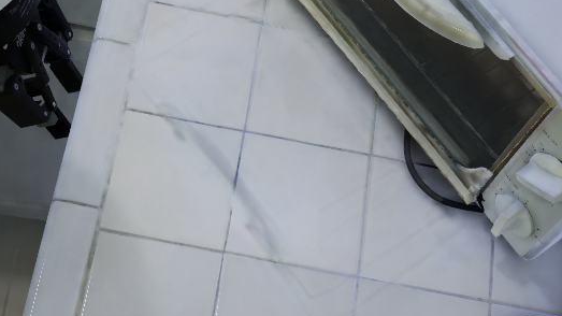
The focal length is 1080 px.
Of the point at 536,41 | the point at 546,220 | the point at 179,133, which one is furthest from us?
the point at 179,133

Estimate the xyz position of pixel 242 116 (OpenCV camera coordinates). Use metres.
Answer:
(-0.034, -0.036, 0.933)

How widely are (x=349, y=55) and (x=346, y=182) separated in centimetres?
11.1

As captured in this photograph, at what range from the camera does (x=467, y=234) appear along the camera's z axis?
919mm

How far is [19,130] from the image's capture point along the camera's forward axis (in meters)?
1.423

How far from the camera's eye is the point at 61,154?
148.0 cm

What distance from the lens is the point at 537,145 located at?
78.9cm

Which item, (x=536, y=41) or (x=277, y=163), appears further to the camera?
(x=277, y=163)

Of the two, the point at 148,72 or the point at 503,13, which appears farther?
the point at 148,72

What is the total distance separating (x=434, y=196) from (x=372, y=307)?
0.375ft

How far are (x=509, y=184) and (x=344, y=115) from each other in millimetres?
170

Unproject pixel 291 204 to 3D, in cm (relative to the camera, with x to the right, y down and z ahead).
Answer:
(0.9, 3.9, 90.5)

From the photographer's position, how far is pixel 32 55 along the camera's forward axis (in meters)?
0.945

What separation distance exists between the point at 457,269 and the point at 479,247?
0.029 metres

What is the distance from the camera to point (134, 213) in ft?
2.888

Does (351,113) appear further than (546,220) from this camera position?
Yes

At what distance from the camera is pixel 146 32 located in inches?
37.53

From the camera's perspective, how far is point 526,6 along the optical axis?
77.6cm

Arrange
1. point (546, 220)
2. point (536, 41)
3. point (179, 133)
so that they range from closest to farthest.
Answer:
1. point (536, 41)
2. point (546, 220)
3. point (179, 133)

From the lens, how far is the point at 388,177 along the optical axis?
0.930 meters

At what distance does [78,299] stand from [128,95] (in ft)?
0.611

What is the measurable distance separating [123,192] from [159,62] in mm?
128

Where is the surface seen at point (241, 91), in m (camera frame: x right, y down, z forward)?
(-0.035, -0.058, 0.943)
